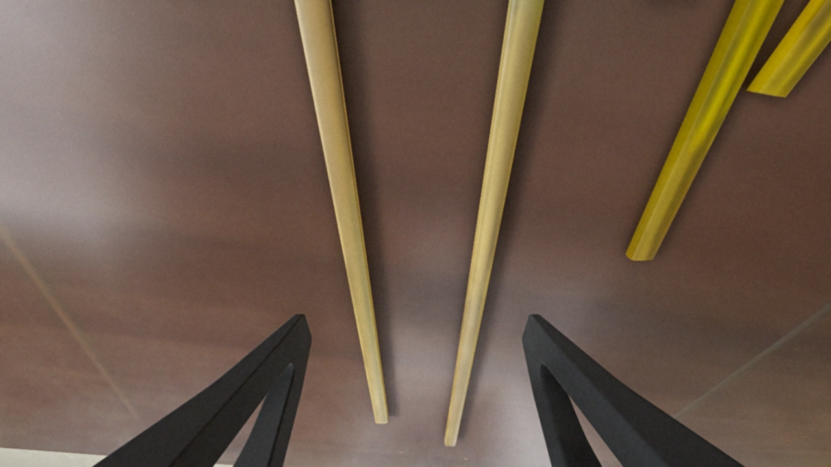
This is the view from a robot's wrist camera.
(1) Is the surface at (813,451) less than 8 in away from the gripper tips or not? (Y/N)
Solution: N
(2) Looking at the image, does the surface at (552,181) sit to the right of the end effector? (Y/N)
Solution: Y
(3) If the gripper were to line up with the surface at (366,283), would it shift left or right? Use a full sentence.
Solution: In the photo, the surface at (366,283) is found to the left of the gripper.
(4) Tell me how much farther the gripper must advance to line up with the surface at (366,283). [inches] Use a full sentence.
Solution: The remaining forward travel before the fingers are even with the surface at (366,283) is 0.6 in.
(5) How much farther forward along the gripper's pointing direction is the surface at (552,181) than the fingertips in inches? Use a full sentence.
Solution: The forward offset of the surface at (552,181) from the gripper's fingertips along the approach axis is 0.8 in.
